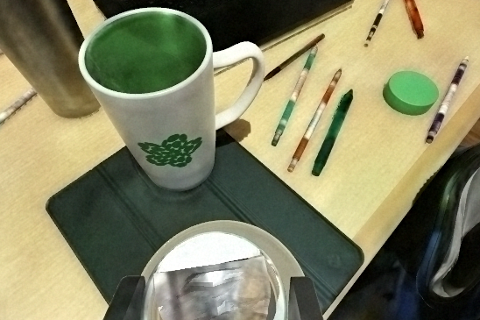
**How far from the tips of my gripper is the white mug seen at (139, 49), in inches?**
7.6 in

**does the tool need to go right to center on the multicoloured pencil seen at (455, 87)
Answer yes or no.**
yes

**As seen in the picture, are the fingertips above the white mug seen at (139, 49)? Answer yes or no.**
no

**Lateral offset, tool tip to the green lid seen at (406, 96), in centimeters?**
right by 21.8 cm

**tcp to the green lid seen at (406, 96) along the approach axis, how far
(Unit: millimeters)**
277 mm

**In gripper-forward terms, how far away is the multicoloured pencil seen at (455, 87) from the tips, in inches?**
11.8 in

